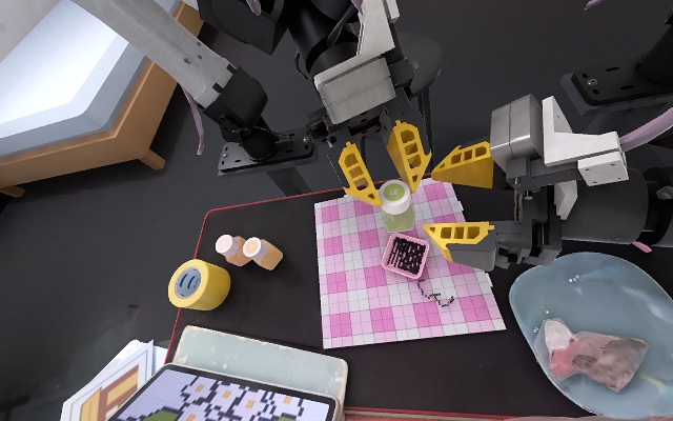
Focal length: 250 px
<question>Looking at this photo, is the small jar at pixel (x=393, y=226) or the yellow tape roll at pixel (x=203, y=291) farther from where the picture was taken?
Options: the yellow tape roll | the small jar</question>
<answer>the yellow tape roll</answer>
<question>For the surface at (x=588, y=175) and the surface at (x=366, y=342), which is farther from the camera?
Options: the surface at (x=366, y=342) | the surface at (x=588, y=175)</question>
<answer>the surface at (x=366, y=342)</answer>
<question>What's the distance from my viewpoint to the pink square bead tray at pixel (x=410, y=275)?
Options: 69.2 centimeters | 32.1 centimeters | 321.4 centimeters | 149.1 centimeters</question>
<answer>32.1 centimeters</answer>
